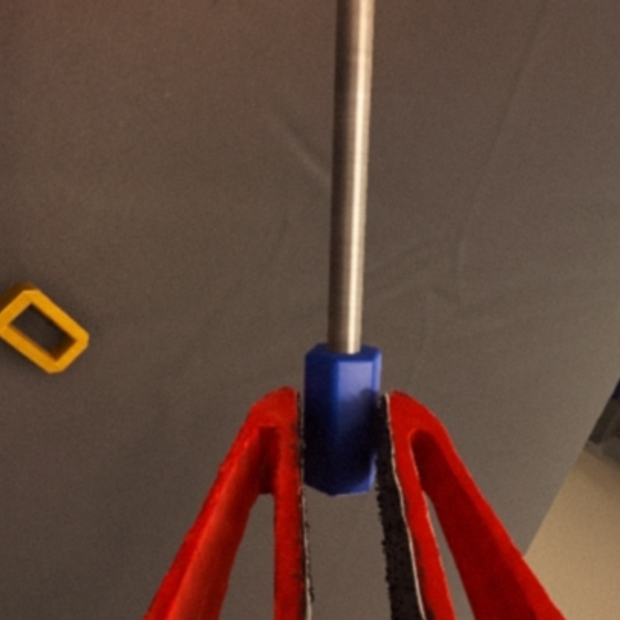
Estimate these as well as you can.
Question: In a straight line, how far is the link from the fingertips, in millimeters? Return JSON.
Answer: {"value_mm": 126}

